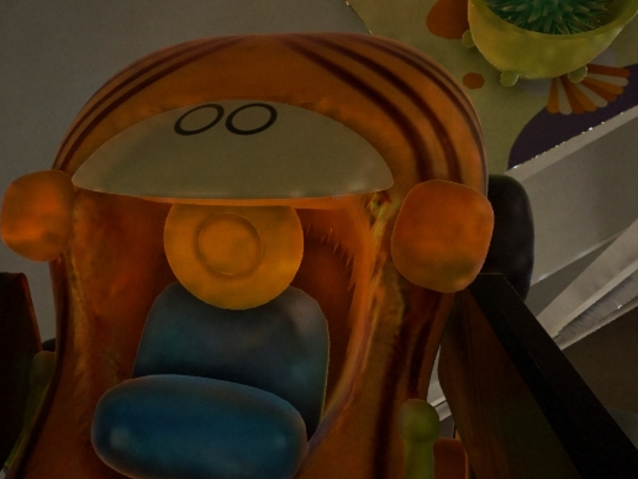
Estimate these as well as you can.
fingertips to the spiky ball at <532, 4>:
17.5 centimeters
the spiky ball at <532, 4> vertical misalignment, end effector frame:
up by 3.7 centimeters
